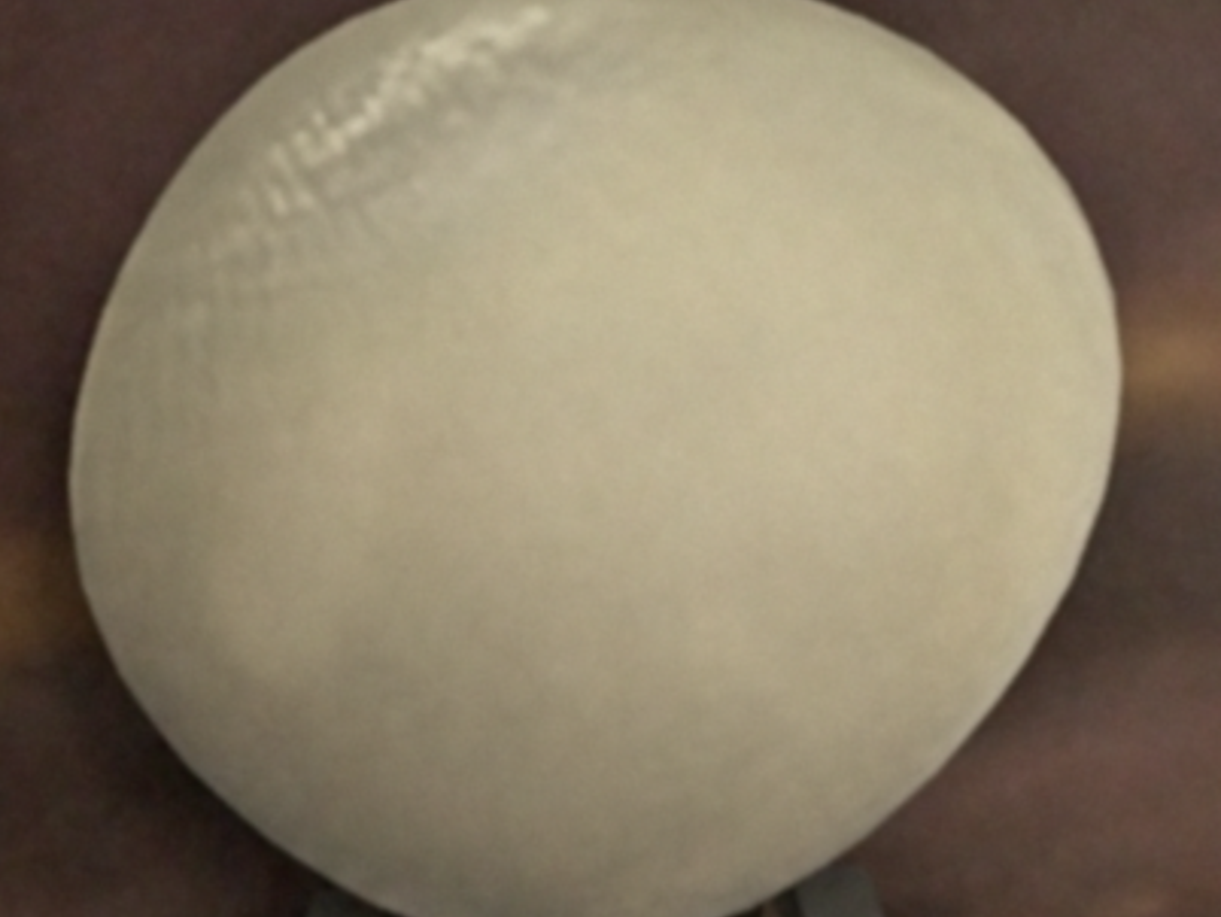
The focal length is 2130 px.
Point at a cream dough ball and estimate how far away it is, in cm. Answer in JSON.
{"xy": [763, 308], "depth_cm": 11.8}
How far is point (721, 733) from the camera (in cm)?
12.1
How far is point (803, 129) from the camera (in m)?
0.124
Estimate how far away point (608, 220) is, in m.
0.117
